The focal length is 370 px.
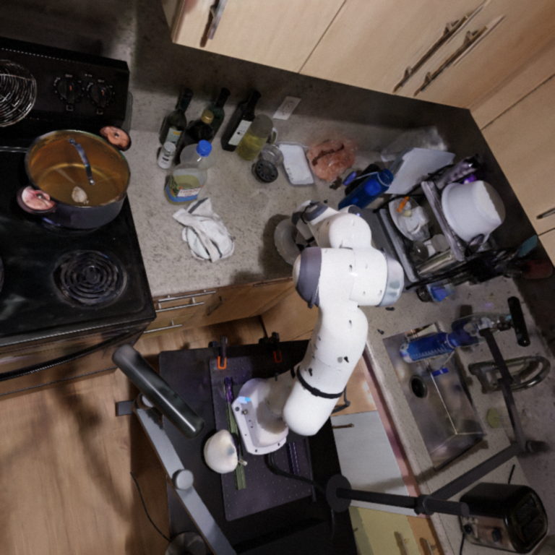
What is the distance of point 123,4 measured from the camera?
0.909m

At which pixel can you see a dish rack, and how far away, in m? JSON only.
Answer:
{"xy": [402, 241], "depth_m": 1.761}

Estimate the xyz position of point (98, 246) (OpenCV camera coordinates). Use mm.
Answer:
(-502, -86, 1043)

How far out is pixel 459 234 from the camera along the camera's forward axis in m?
1.466

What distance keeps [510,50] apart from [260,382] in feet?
3.996

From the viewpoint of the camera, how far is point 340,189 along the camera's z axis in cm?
174.6

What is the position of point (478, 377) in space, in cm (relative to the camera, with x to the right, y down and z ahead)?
(93.1, 46.3, 172.1)

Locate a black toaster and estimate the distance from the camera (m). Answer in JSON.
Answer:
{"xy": [517, 509], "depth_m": 1.246}

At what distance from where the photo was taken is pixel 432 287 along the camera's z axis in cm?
165.9

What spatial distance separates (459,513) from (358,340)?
1.743ft

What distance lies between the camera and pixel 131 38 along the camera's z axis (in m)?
0.995

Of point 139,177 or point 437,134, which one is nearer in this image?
point 139,177

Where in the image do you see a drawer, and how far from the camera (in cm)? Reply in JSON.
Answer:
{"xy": [155, 329], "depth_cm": 157.6}

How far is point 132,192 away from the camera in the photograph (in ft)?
3.964

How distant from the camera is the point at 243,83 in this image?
1.266 meters

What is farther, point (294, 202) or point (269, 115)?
point (294, 202)

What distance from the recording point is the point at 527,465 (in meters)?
1.606

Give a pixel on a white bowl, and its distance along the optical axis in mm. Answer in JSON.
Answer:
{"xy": [475, 209], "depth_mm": 1411}

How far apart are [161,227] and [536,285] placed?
1456 mm

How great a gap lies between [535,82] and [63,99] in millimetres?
1375

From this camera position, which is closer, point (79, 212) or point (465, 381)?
point (79, 212)
